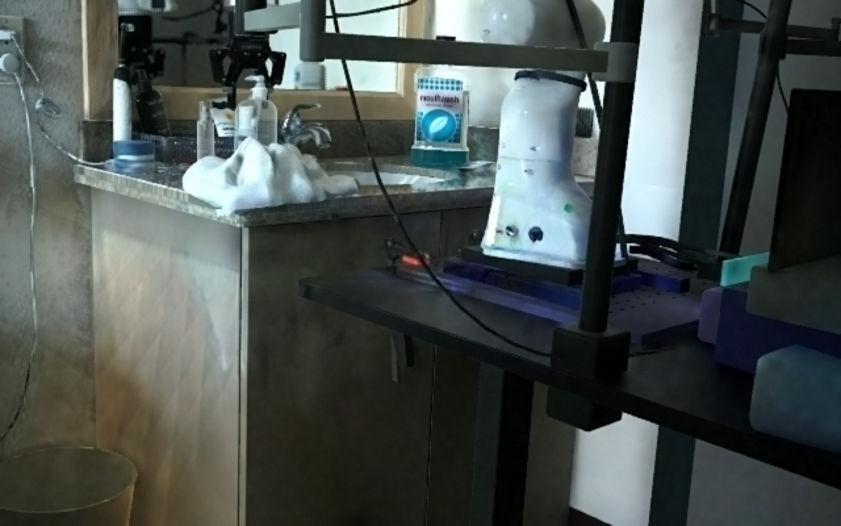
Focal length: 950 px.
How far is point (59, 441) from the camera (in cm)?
183.6
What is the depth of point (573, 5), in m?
1.317
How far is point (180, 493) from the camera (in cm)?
164.5
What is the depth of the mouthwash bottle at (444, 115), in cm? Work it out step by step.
Real size ~ 11.1 cm
Endpoints: (416, 114), (468, 116)
Size in the image = sqrt((468 - 416)**2 + (116 - 114)**2) = 52 px
Distance from the camera = focal length * real size / size in the image = 950 * 11.1 / 52 = 202.8 cm
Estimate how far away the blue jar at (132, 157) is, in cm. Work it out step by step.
Real size ~ 6.6 cm
Endpoints: (114, 157), (153, 157)
Size in the image = 153 - 114 = 39 px
Distance from the camera = focal length * real size / size in the image = 950 * 6.6 / 39 = 160.8 cm
